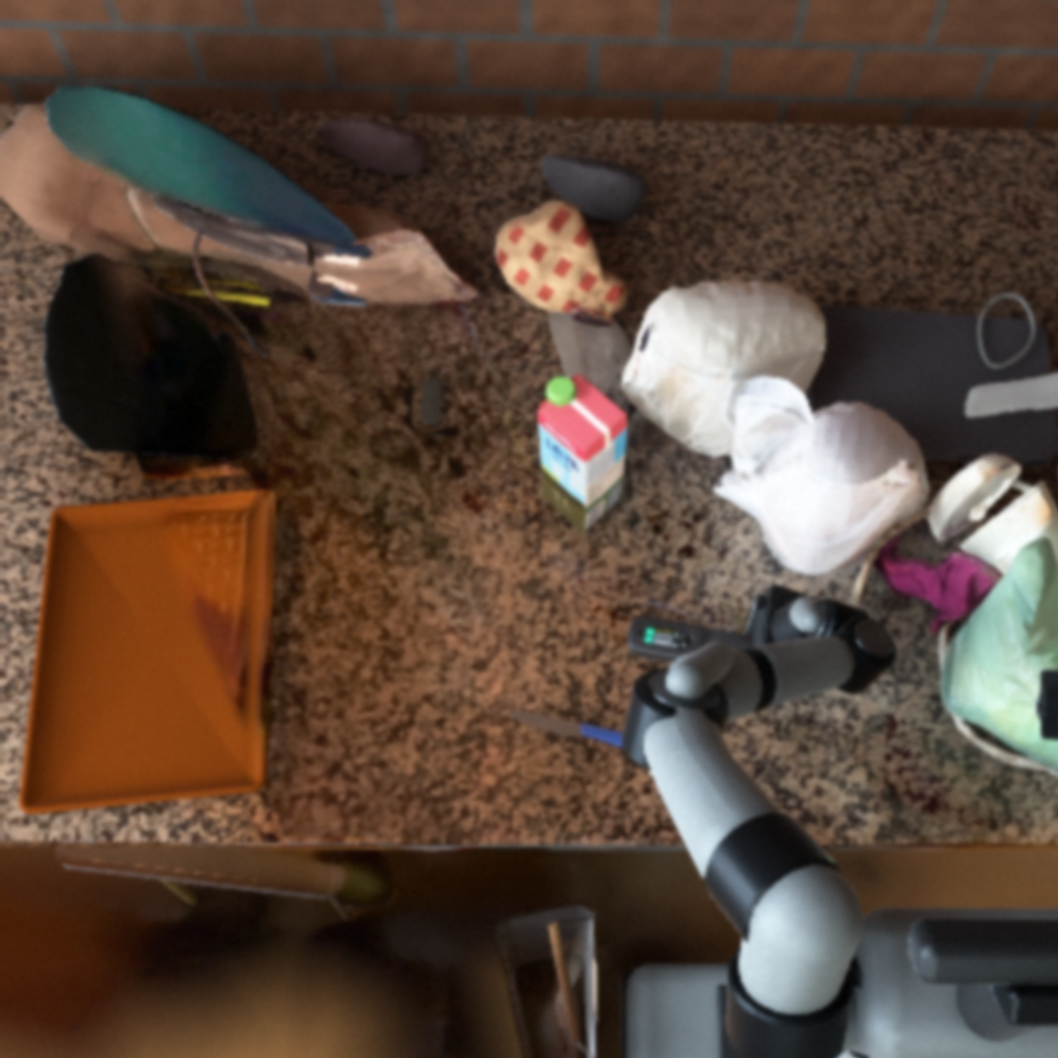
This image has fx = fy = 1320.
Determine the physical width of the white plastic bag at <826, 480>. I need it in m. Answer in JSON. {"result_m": 0.24}
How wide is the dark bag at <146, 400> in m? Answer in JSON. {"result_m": 0.26}
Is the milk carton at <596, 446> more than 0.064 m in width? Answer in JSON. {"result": true}
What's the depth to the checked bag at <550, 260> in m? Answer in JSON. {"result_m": 1.77}
